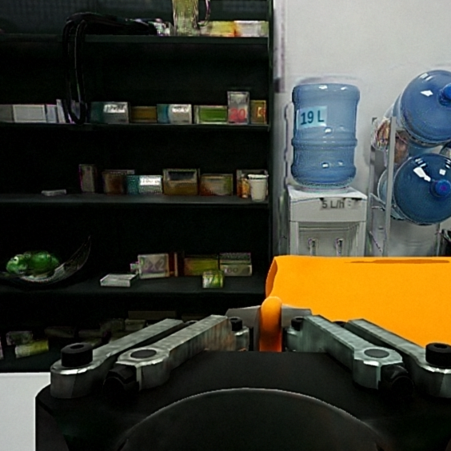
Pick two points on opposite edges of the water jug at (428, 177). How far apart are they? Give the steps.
Actual span ~ 27.7 cm
Endpoints: (428, 152), (428, 223)
Span in the image = 223 - 152 = 71 px
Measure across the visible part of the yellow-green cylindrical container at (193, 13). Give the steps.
Actual span ~ 13.0 cm
Endpoints: (173, 13), (210, 13)
Span in the image = 210 - 173 = 37 px
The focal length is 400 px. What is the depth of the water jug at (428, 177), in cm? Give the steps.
Distance from the camera = focal length * actual span / span in the image = 400 * 27.7 / 71 = 156.1 cm
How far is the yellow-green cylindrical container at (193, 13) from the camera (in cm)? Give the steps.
Distance from the camera = focal length * actual span / span in the image = 400 * 13.0 / 37 = 140.5 cm
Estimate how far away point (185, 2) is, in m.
1.421
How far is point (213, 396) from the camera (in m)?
0.057
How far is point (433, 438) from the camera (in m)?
0.072
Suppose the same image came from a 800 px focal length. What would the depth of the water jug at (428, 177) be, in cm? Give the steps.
Distance from the camera = focal length * actual span / span in the image = 800 * 27.7 / 71 = 312.1 cm
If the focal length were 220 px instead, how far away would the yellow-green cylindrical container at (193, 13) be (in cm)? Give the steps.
Distance from the camera = focal length * actual span / span in the image = 220 * 13.0 / 37 = 77.3 cm
